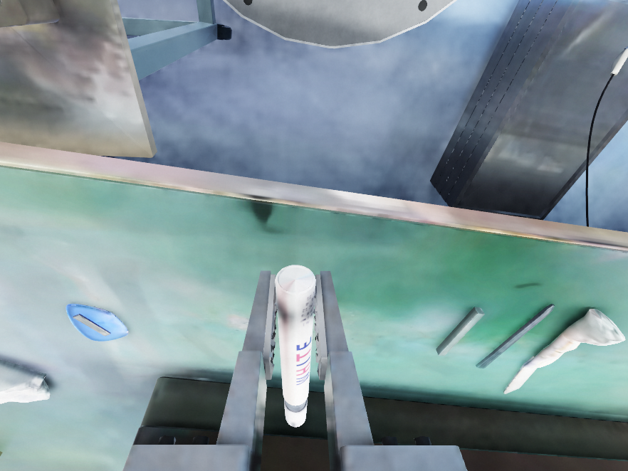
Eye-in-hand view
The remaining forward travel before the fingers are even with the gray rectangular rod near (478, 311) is 2.7 cm.
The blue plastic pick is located 14.0 cm from the end effector's fingertips.
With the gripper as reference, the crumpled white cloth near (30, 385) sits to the left.
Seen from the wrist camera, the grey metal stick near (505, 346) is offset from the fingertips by 15.4 cm to the right.
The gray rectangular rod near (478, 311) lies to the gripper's right.
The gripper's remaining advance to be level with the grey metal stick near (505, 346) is 2.8 cm.
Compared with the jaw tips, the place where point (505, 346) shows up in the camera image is lower.
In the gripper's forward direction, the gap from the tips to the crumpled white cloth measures 1.6 cm.
